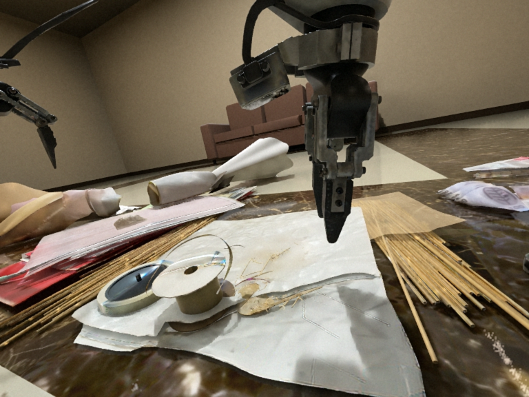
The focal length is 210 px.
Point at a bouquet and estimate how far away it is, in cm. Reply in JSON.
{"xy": [259, 156], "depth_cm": 91.0}
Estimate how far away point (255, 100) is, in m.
0.163
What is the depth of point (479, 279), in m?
0.201
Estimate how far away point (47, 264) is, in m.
0.380
